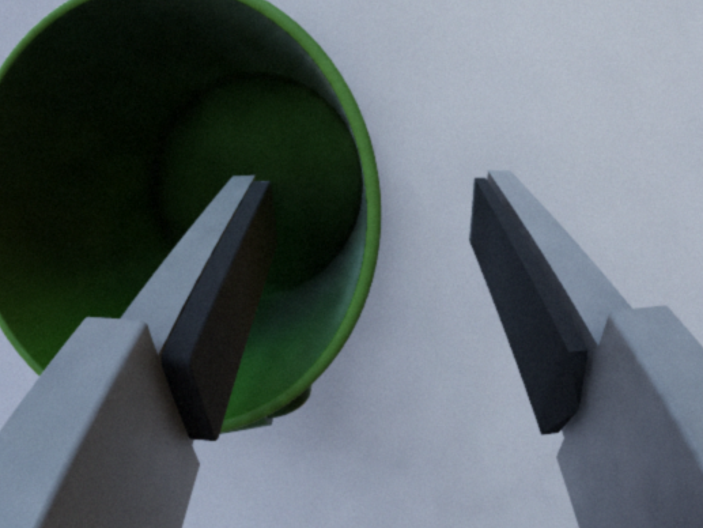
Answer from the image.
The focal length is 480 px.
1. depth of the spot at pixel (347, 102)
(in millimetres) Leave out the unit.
64
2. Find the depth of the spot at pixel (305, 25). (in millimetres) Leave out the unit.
144
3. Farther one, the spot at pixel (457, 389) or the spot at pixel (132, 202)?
spot at pixel (457, 389)
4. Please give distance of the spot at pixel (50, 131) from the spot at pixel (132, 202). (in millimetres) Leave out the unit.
51
